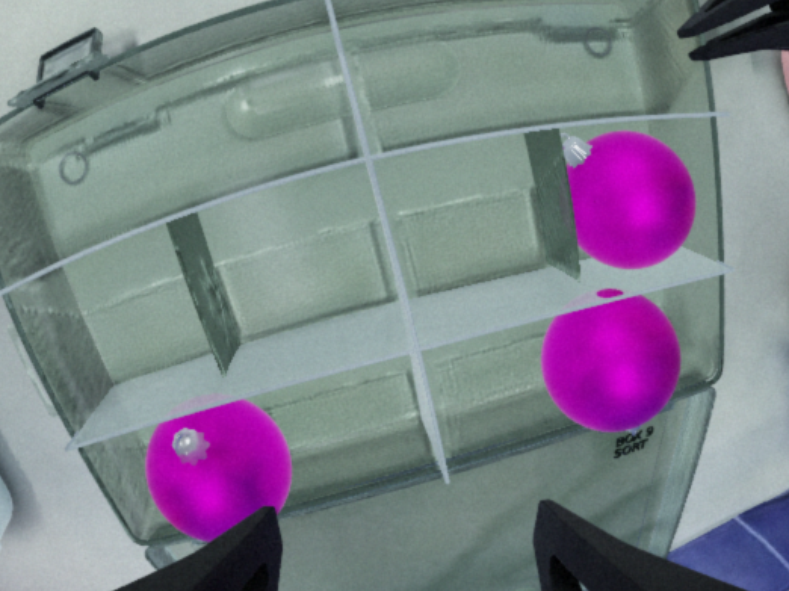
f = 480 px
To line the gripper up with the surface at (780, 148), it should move 23.1cm right and 12.3cm up.
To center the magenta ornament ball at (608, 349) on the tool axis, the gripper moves 7.1cm right and 2.6cm up.
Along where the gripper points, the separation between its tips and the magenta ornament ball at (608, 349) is 5.4cm.
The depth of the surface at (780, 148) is 20.9cm.
